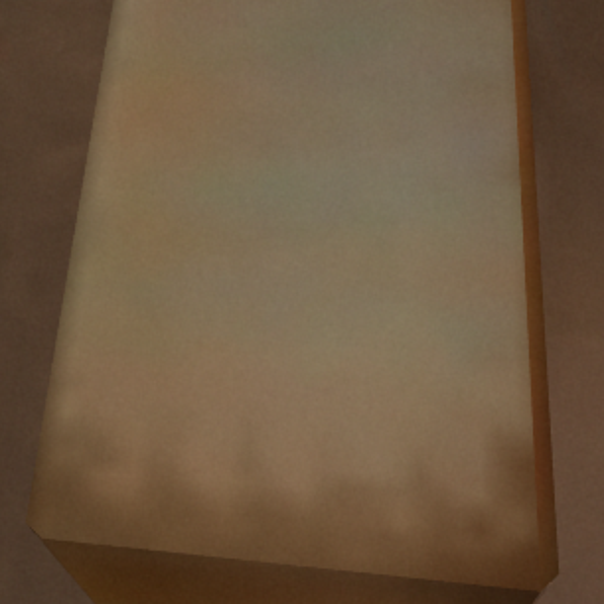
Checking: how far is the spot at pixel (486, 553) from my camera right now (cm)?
3 cm
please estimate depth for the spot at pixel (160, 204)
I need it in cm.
4 cm
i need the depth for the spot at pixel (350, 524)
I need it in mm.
34 mm
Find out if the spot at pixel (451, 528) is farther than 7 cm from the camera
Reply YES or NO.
NO
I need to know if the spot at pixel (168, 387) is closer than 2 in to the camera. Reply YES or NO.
YES
